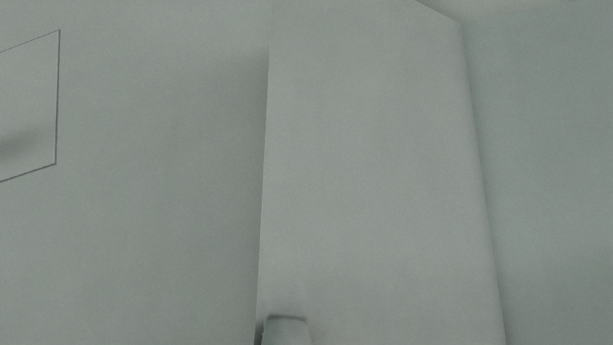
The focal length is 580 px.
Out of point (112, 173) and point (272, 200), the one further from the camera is point (112, 173).
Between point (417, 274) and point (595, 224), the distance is 5 centimetres.
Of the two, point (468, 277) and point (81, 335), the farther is point (81, 335).
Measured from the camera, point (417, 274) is 13 centimetres away.
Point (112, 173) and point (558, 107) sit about 15 centimetres from each other.
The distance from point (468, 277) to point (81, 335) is 12 centimetres.
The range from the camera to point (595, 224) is 15 centimetres.
